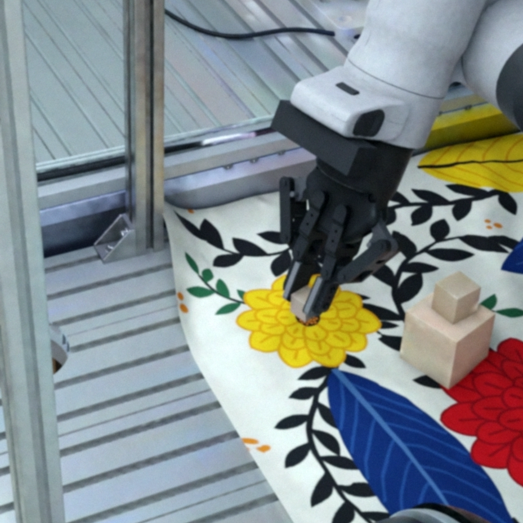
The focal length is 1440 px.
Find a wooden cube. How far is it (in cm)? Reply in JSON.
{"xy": [455, 304], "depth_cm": 128.8}
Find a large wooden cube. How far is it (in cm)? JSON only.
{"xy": [425, 342], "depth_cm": 131.4}
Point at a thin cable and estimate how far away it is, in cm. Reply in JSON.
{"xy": [275, 31], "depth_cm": 166.4}
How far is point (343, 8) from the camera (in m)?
1.701
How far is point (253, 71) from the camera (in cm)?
160.9
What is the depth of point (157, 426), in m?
1.274
